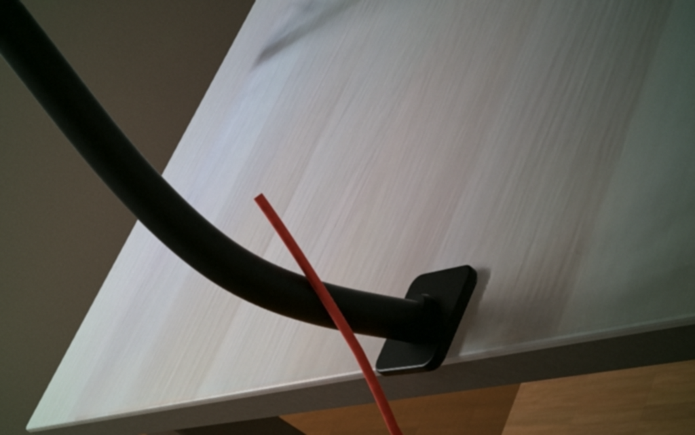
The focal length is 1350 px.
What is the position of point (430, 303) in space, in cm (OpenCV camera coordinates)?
(3.5, 3.6, 57.3)

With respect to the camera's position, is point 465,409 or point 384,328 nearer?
point 384,328

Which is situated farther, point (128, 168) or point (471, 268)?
point (471, 268)

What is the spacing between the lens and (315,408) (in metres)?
0.674

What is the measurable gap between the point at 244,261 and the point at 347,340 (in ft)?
0.180

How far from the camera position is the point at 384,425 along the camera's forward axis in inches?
81.70

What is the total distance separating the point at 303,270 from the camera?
1.766 feet

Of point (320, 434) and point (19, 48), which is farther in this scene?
point (320, 434)

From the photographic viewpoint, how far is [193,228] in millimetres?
514

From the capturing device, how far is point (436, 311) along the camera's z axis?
22.54 inches

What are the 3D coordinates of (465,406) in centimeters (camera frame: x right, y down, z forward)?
(16.8, 26.8, 192.8)

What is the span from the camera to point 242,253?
1.721ft

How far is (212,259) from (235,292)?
1.8 centimetres

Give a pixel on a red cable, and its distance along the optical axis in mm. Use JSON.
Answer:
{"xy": [332, 306], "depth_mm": 540}

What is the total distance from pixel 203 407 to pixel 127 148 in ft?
0.895

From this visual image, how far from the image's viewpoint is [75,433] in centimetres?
90.8

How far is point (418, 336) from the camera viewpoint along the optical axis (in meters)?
0.571

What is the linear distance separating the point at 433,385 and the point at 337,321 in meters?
0.069
